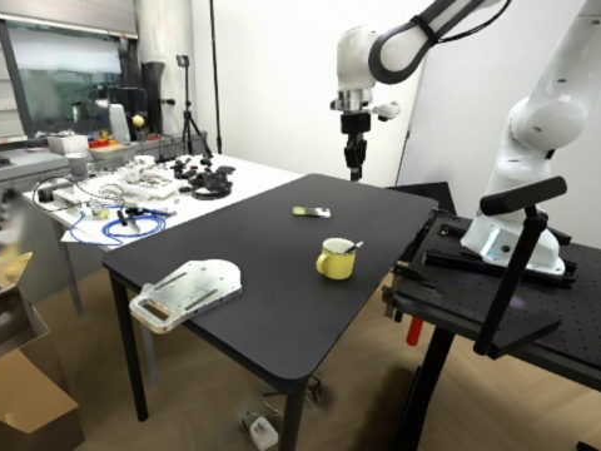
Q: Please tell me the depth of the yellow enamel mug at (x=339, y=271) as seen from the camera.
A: 0.9 m
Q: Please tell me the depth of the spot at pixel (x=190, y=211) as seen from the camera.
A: 1.3 m
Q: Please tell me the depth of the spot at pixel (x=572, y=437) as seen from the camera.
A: 1.4 m
